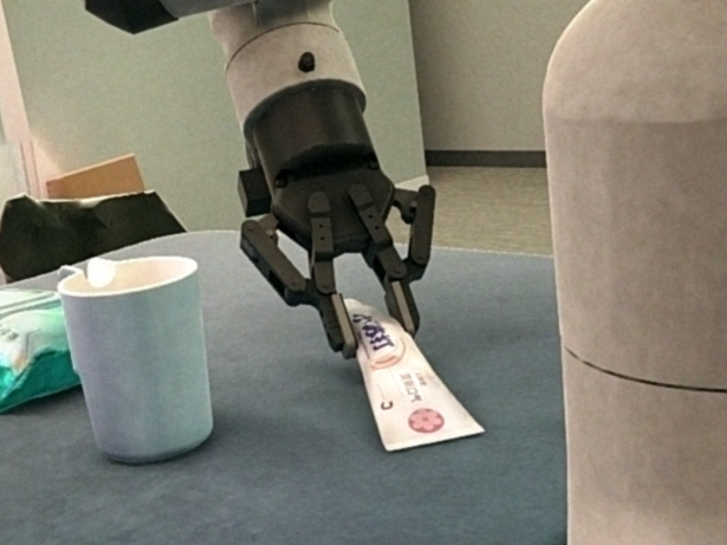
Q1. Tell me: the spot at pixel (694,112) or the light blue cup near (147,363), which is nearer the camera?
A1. The spot at pixel (694,112), by the look of it.

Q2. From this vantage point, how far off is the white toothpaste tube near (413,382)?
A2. Looks like 0.701 metres.

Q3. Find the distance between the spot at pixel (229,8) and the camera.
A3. The depth is 0.830 metres.

